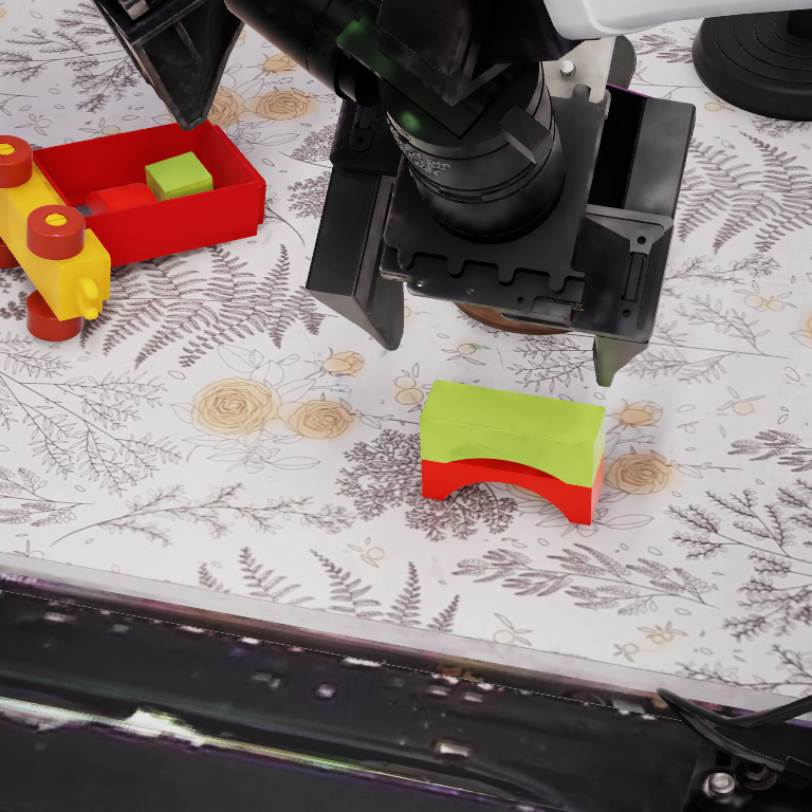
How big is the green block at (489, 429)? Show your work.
Actual size ~ 8.0 cm
Edge pixels: (419, 418), (604, 448)
Size in pixels = sqrt((604 - 419)**2 + (448 - 418)**2) = 187 px
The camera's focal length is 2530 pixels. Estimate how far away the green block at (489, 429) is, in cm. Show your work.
Depth = focal length * actual size / size in pixels = 2530 * 8.0 / 187 = 108.2 cm
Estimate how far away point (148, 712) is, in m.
1.021
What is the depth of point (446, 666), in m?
1.052
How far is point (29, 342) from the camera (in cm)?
119.5
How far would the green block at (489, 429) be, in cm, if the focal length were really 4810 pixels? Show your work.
Depth = focal length * actual size / size in pixels = 4810 * 8.0 / 187 = 205.8 cm
